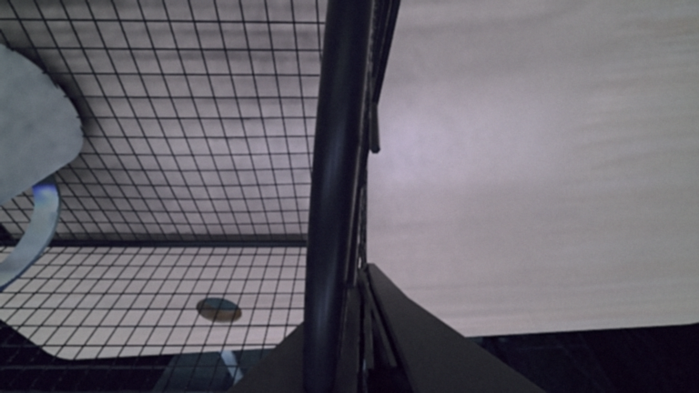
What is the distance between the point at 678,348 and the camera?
1194mm

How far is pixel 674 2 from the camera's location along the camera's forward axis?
0.499 ft

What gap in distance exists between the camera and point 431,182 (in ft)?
0.711

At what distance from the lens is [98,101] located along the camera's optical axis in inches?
7.14

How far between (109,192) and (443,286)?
0.306 m

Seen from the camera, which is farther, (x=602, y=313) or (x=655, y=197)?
(x=602, y=313)

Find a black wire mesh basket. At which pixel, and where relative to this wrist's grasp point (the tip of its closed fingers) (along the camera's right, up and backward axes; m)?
(359, 92), offset (-0.004, 0.041, 0.078)

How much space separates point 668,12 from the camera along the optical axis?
15.5 cm

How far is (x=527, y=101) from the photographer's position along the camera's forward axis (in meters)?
0.182

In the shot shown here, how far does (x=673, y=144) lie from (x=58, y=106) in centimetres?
39.7

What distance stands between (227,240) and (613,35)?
0.295 meters

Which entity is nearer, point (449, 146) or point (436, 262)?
point (449, 146)

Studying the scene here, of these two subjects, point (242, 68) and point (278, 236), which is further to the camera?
point (278, 236)

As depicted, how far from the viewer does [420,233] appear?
0.808ft

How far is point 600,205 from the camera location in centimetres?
22.9

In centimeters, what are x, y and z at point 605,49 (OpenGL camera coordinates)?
(15.0, 8.6, -16.5)

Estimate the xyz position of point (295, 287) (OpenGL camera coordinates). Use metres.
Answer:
(-0.055, -0.093, -0.288)

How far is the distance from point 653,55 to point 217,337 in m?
0.457
